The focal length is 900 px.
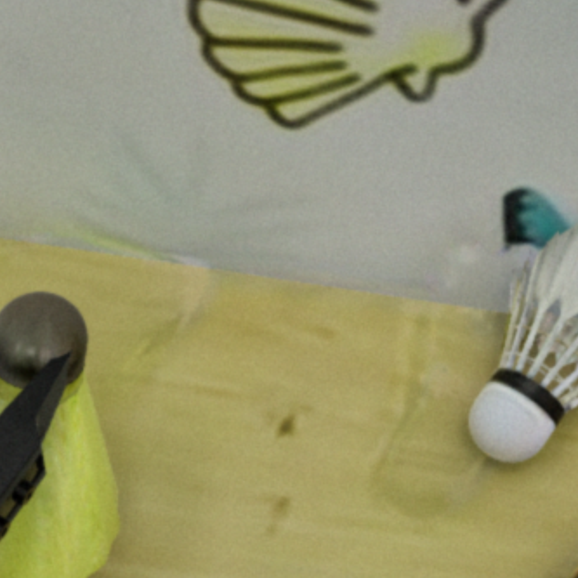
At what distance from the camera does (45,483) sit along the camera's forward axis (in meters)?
0.244

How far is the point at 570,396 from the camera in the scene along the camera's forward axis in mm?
313

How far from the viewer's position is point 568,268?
0.312m

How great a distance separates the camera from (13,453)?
20.8 cm

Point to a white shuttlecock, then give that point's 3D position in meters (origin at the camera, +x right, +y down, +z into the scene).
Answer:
[523, 426], at (0.076, 0.044, 0.306)

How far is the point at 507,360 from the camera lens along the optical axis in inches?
13.14

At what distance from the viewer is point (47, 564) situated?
0.833 feet

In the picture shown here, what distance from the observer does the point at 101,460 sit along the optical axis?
10.42 inches

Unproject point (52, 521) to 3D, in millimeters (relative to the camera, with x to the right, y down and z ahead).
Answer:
(-66, 64, 250)

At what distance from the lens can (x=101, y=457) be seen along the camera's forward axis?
265 millimetres
